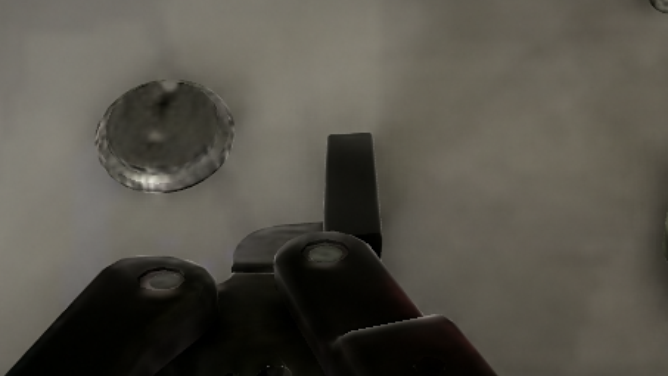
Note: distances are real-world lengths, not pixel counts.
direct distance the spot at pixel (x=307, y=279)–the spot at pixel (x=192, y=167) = 70 mm
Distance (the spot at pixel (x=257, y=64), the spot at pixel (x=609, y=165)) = 67 mm
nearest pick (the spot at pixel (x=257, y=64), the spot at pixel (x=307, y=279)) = the spot at pixel (x=307, y=279)
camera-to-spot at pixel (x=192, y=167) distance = 185 mm
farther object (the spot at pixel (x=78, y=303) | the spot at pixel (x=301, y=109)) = the spot at pixel (x=301, y=109)
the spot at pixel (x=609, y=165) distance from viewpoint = 185 mm
